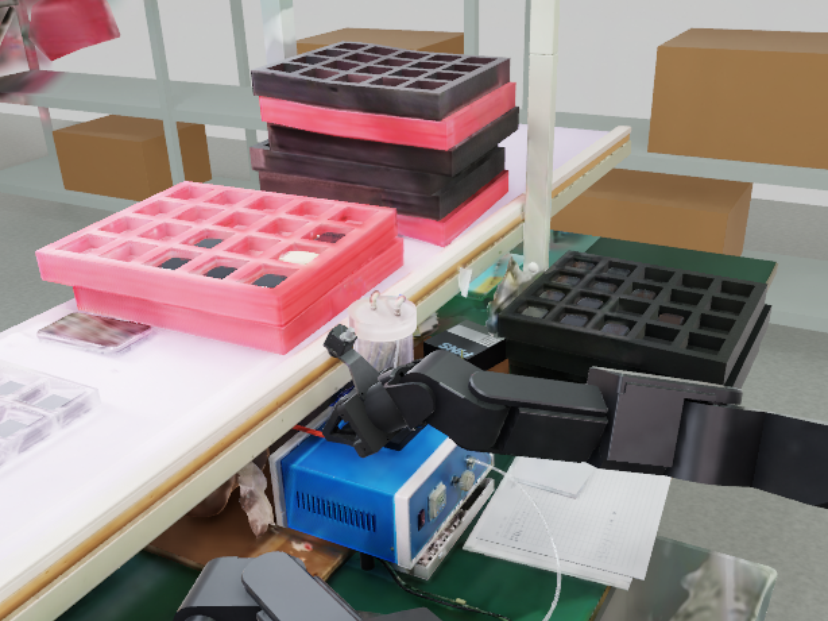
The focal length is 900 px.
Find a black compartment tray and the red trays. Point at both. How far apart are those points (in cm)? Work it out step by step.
Black compartment tray: at (428, 74), depth ≈ 137.6 cm
Red trays: at (177, 222), depth ≈ 127.0 cm
Offset across the image ≈ 43.2 cm
Depth offset = 137.6 - 127.0 = 10.6 cm
Straight-line distance = √(offset across the image² + depth offset²) = √(43.2² + 10.6²) = 44.5 cm
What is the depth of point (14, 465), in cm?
88.2
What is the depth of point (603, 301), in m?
1.44
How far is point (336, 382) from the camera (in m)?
1.08
